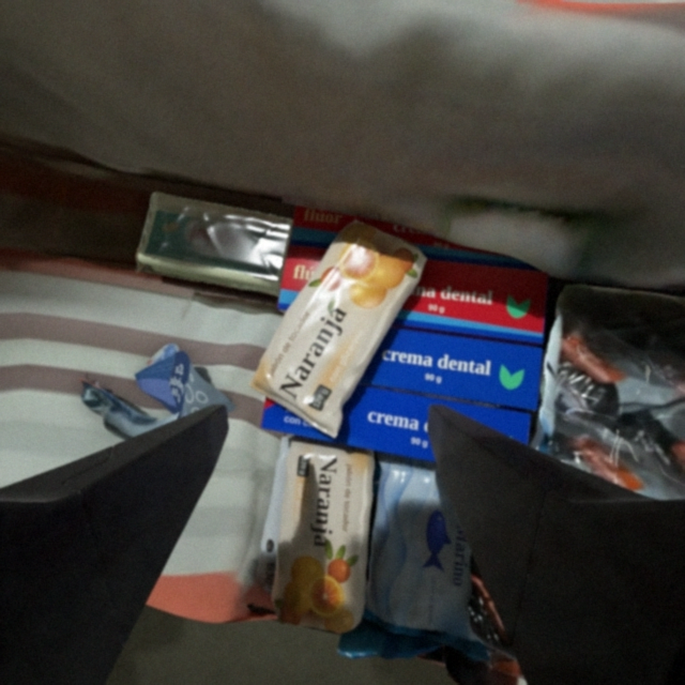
The point at column 485, row 273 and the blue patterned packaging at column 166, row 369: which one is nearer to the camera?
point at column 485, row 273
I want the one farther from the camera, the cream soap bar at column 324, row 592 or the wrapped soap bar at column 258, row 239.
wrapped soap bar
What's the as-the-crow-flies distance from the cream soap bar at column 324, row 592 to the blue patterned packaging at column 166, row 369? I need it in inches.
7.3
Need depth of the toothpaste box at column 499, row 367 from the camera. I need it in inches.
6.6
What's the depth to the bagged cleaning scrubber at column 606, row 384? I need it in inches.
6.9
Say the depth of the point at column 363, row 413. I need it in inches.
6.8
Quick one: depth of the point at column 347, row 290? I need it in inches.
6.2
